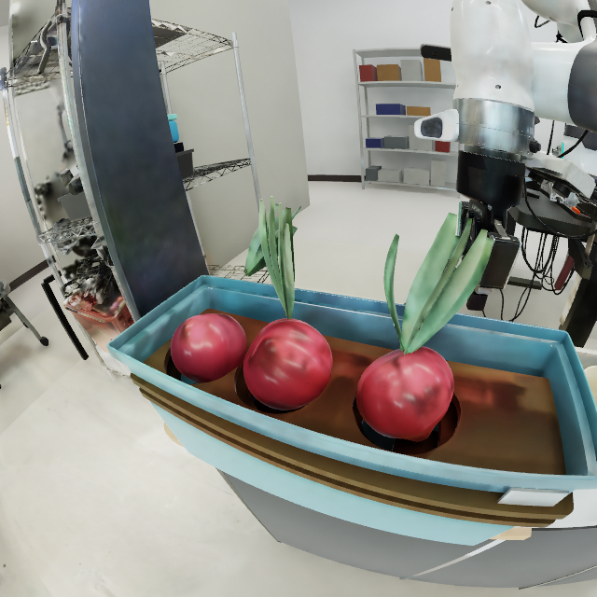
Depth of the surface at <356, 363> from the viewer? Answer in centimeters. Approx. 15.7 centimetres.
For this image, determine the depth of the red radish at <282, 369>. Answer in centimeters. Approx. 14.3 centimetres.
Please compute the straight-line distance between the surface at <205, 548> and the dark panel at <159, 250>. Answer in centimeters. Approx. 80.6 centimetres.
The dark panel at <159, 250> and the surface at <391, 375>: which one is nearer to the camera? The surface at <391, 375>.
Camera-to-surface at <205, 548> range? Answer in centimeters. Approx. 56.7 centimetres.
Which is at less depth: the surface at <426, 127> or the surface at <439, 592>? The surface at <426, 127>.
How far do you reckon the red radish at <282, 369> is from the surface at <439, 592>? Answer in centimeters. Approx. 79.8 centimetres.
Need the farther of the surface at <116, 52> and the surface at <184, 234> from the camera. The surface at <184, 234>.
